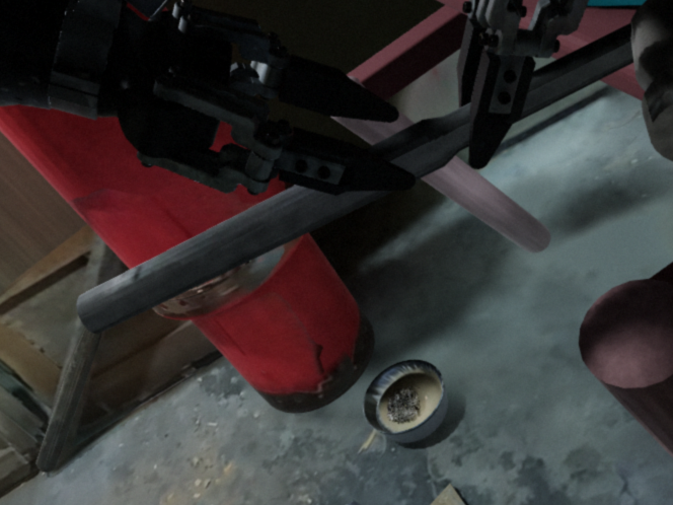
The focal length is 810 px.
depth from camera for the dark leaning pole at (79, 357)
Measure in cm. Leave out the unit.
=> 110.5
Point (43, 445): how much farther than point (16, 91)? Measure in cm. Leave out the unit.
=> 83.6
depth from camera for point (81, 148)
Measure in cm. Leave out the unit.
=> 73.9
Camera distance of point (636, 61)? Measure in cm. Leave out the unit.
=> 33.4
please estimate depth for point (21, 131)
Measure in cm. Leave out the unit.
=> 73.6
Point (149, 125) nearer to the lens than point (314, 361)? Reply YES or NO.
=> YES.
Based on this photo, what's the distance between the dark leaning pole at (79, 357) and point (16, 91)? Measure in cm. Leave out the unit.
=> 84.0
